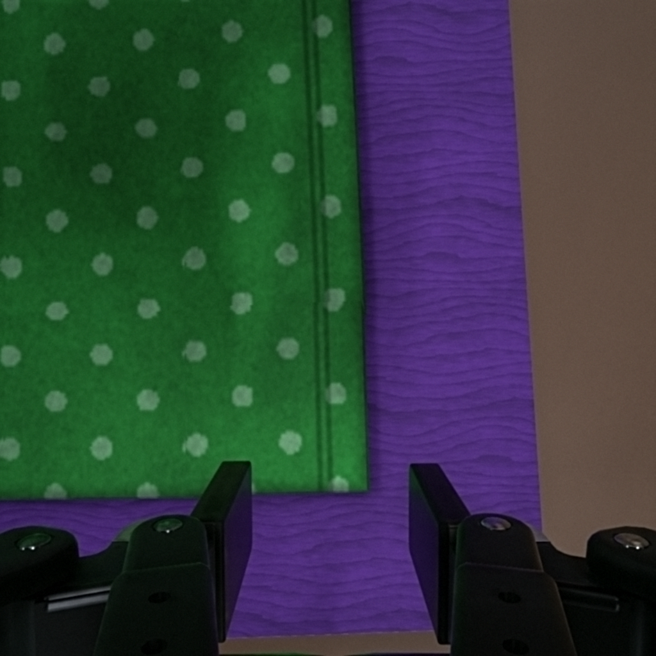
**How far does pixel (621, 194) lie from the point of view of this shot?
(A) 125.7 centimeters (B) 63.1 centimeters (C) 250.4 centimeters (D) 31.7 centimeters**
D

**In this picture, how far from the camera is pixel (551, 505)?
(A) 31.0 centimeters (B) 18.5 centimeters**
A

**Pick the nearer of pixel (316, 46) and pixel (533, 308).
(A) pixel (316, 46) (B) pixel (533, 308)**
A

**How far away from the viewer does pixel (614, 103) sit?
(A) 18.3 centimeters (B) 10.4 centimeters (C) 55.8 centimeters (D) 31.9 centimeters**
D

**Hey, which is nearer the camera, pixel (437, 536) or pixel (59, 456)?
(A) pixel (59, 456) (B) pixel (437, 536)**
B

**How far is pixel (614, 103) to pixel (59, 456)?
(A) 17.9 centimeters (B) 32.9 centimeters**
B

